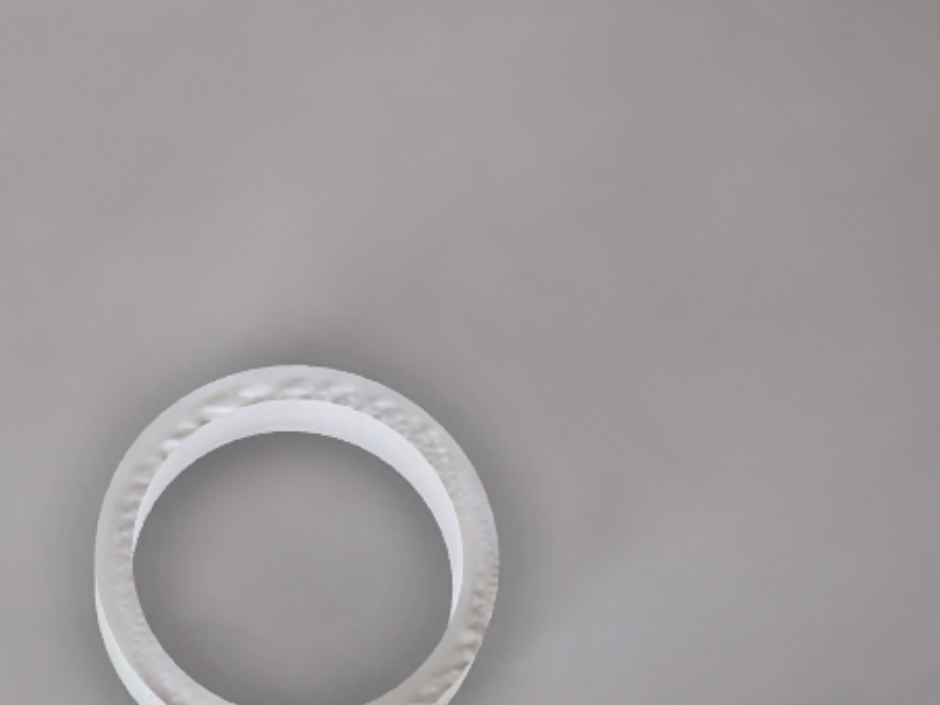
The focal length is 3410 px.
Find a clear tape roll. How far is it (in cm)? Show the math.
Position in the image: (129, 650)
Opposite edges: (95, 570), (498, 570)
Apparent size = 498 - 95 = 403 px
Actual size ≈ 4.5 cm
Distance = focal length · actual size / apparent size = 3410 · 4.5 / 403 = 38.1 cm
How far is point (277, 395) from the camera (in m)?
0.39
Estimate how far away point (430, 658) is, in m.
0.38
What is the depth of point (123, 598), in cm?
37.7
